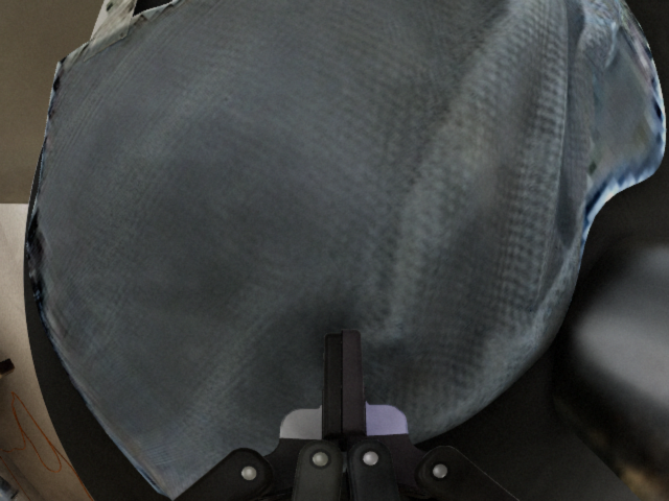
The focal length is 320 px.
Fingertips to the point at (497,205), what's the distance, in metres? Roughly 0.082m
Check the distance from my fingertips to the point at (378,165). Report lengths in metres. Roughly 0.068m
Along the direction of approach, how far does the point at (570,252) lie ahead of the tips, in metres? Roughly 0.031m
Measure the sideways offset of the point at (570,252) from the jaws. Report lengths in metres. Right: 0.110m
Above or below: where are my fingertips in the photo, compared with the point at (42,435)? Above
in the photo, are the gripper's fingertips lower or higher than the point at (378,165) Lower
